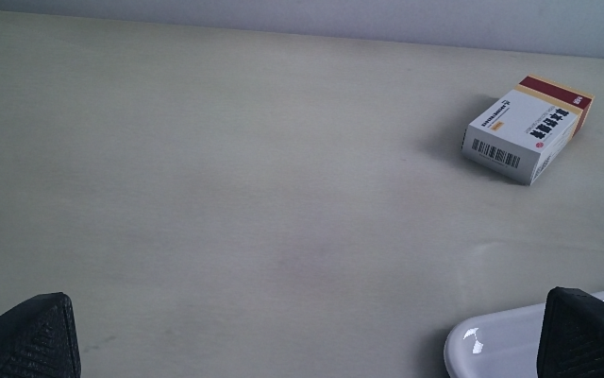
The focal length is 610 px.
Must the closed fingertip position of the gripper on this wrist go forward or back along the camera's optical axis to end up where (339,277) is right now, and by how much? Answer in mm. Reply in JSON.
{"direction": "forward", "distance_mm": 256}

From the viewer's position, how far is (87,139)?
48.1cm

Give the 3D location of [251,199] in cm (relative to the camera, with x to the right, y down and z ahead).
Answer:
(-3.6, 0.8, 43.6)

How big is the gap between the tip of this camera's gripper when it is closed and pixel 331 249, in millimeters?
276

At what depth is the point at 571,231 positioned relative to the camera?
43.2cm

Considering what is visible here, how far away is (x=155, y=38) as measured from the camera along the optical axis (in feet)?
2.081

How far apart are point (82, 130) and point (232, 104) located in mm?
128

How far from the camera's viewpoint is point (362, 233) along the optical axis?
0.415 metres

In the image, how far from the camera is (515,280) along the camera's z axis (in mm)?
390

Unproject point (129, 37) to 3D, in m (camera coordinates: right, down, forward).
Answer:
(-0.178, -0.157, 0.632)

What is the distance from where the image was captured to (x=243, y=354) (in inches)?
13.02

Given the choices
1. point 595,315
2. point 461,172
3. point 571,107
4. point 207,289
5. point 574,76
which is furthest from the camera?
point 574,76

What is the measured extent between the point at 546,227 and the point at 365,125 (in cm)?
17.2

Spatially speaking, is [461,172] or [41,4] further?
[41,4]

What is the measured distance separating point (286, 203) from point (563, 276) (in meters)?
0.191

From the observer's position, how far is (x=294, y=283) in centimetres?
37.5

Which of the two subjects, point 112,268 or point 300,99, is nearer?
point 112,268

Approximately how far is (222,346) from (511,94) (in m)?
0.336

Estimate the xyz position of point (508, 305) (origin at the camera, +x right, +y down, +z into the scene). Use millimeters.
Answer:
(126, 71, 373)

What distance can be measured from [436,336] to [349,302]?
54mm

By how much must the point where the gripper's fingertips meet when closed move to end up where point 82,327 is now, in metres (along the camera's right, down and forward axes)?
(-0.123, 0.047, 0.212)

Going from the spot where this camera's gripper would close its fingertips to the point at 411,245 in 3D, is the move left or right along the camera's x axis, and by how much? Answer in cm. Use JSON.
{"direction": "right", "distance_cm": 7.2}

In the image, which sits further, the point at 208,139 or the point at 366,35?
the point at 366,35

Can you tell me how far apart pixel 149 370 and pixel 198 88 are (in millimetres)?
303

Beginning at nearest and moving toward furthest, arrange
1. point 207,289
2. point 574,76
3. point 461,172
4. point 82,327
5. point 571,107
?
point 82,327
point 207,289
point 461,172
point 571,107
point 574,76

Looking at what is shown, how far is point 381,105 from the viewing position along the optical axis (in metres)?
0.556

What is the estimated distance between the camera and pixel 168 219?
41.3cm
